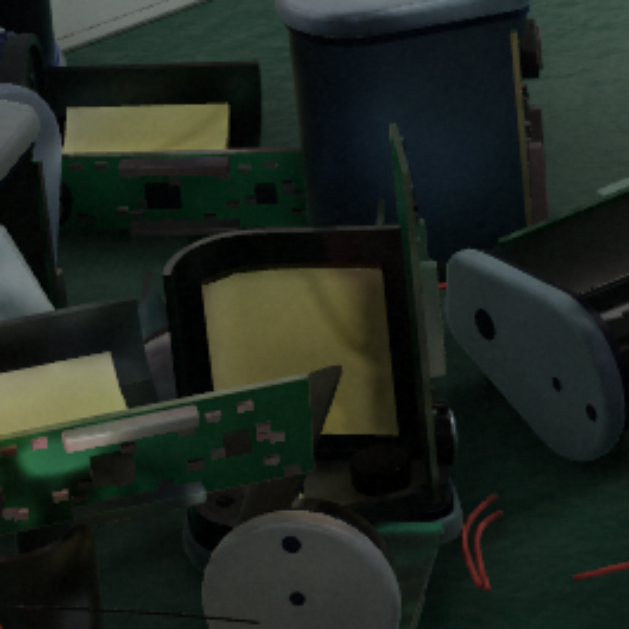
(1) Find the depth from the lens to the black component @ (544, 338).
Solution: 727 millimeters
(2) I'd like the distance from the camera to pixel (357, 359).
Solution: 717 millimeters
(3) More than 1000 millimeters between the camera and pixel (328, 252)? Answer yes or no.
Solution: no
